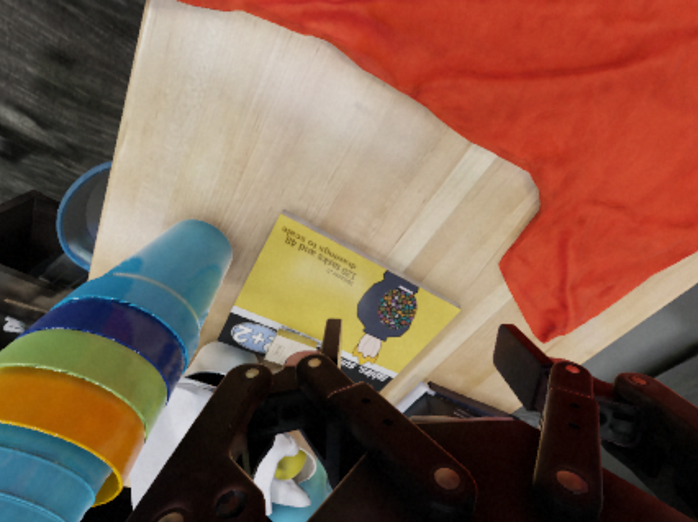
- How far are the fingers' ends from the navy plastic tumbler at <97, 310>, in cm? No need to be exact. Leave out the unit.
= 19
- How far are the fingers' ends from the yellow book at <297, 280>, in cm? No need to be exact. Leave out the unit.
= 23
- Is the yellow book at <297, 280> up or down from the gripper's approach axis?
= down
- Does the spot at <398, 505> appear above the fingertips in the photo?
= no
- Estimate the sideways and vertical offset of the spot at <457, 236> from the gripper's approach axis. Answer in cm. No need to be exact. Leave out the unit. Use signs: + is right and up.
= [8, 1]
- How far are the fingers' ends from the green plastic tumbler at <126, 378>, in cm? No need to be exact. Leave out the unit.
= 16
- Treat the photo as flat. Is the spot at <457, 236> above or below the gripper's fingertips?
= above
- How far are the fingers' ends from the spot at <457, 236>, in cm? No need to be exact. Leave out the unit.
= 21
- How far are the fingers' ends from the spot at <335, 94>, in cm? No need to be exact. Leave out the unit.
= 22
